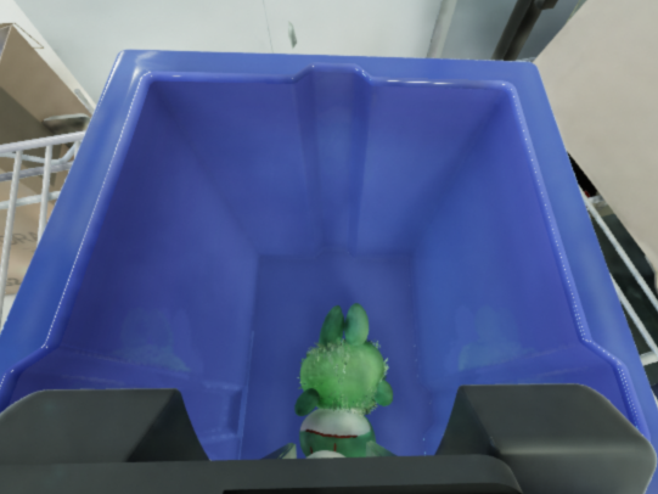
Comparing pixel (x=461, y=32) and the green plush toy seen at (x=341, y=393), the more distant object is pixel (x=461, y=32).
The distance between the lens and pixel (x=378, y=259) is 22 centimeters.
Of pixel (x=359, y=413) and pixel (x=509, y=220), nearest the camera position is pixel (x=509, y=220).
The Euclidean distance from the green plush toy seen at (x=341, y=393) to pixel (x=400, y=127) measures 12 centimeters.
